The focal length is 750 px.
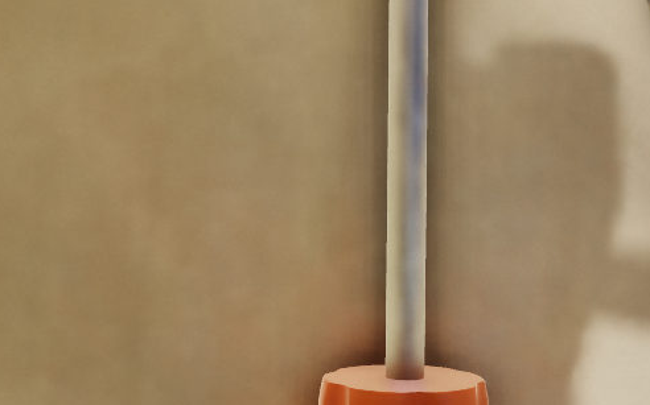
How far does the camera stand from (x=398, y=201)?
12.8cm

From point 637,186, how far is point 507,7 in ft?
0.141

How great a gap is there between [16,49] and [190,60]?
33 mm

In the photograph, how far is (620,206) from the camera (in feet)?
0.474

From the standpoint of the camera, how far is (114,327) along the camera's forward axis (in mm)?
145

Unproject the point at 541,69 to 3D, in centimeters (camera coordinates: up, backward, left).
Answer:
(2.6, -14.5, -4.2)

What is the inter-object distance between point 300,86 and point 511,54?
0.041 meters

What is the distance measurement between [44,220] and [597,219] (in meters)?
0.107

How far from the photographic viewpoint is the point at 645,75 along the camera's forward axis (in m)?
0.145

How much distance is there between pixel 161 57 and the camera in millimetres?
146

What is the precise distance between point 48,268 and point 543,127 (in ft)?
0.326

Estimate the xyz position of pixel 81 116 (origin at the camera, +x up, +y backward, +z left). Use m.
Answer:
(0.016, -0.146, 0.047)

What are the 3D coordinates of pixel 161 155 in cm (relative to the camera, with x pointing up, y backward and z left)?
(0.9, -14.5, 3.1)

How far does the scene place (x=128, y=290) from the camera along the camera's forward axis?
5.70 inches

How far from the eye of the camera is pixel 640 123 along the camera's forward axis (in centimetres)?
14.5

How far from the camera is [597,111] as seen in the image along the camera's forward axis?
0.475ft

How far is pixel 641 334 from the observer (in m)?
0.144

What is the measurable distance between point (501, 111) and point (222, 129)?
5.4cm
